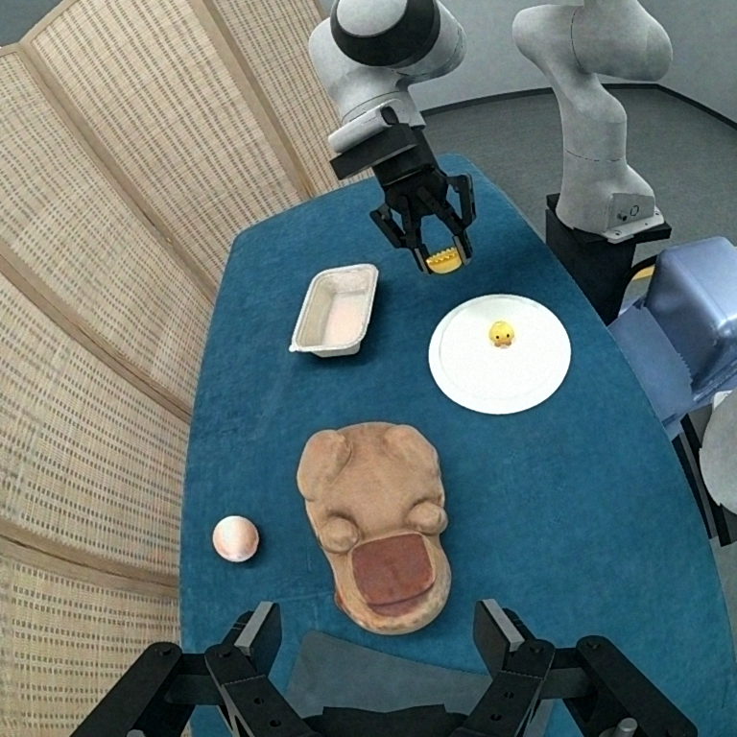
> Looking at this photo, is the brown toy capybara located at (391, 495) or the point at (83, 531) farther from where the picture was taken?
the point at (83, 531)
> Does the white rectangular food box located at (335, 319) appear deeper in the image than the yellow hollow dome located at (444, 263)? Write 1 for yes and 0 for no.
1
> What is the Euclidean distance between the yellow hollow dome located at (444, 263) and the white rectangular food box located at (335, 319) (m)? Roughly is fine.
0.26 m
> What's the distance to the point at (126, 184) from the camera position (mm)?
838 mm
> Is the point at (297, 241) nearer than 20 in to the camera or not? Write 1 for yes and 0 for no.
0
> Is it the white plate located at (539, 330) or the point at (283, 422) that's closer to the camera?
the white plate located at (539, 330)
